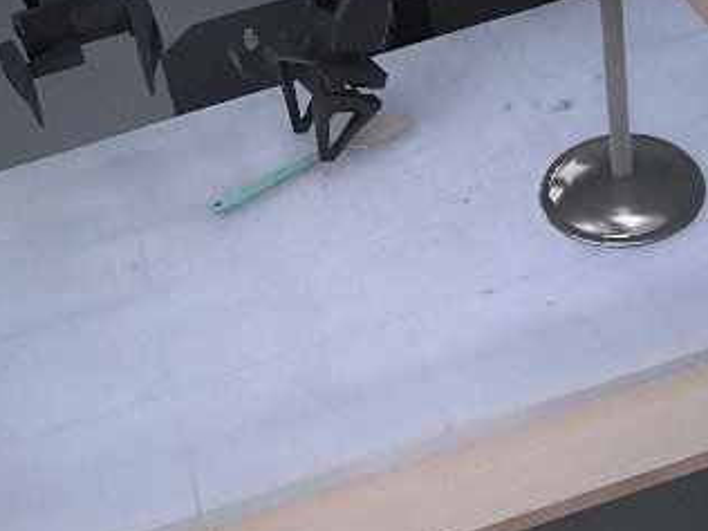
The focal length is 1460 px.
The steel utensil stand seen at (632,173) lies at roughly 1.30 m from the camera.
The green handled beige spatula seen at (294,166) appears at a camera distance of 1.41 m.
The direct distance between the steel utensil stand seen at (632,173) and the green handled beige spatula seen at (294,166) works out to 0.33 m.
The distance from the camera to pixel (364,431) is 1.17 m.
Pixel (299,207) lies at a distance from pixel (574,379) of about 0.34 m.
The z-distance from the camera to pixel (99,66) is 2.71 m.
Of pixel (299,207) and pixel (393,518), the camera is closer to pixel (393,518).
